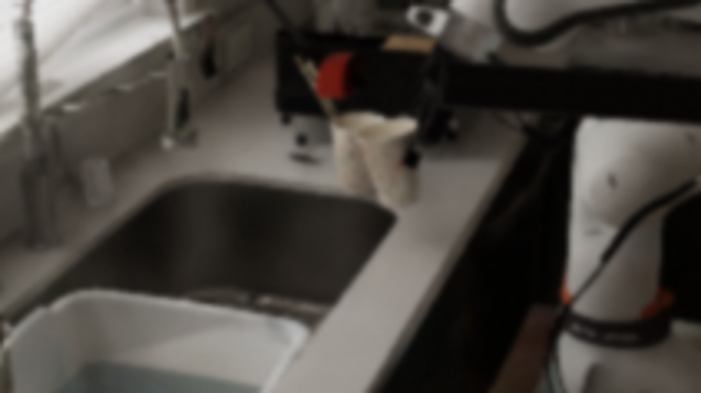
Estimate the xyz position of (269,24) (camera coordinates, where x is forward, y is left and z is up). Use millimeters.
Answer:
(2652, 180, 376)

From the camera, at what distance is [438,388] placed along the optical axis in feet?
6.189

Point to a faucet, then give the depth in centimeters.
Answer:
[38, 176], 165.4 centimeters

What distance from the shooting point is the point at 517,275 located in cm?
245.1

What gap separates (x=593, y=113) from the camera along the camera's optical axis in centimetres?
92.1

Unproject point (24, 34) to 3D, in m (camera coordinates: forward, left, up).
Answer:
(1.584, 0.435, 0.216)

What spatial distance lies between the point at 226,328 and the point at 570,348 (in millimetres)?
451

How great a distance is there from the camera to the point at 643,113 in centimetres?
92.1

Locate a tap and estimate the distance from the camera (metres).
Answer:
(183,130), 1.599 metres

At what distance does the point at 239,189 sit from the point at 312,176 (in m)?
0.125

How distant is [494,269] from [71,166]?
771 millimetres

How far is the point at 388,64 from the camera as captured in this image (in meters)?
1.994

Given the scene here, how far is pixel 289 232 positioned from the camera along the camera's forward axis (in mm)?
1992

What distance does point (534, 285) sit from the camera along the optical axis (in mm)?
2807

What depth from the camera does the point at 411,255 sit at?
1703 mm
